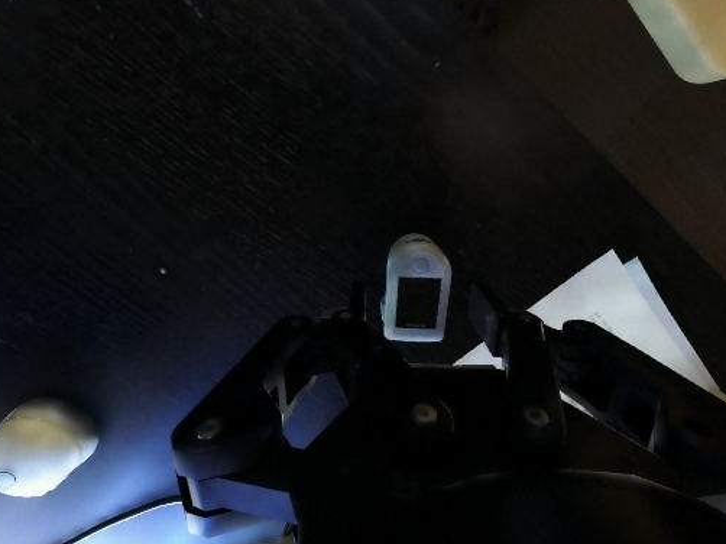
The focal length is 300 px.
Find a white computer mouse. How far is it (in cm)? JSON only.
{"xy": [19, 442], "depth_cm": 20.6}
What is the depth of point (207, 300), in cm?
20.8
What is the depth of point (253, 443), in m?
0.066
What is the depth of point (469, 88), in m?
0.170
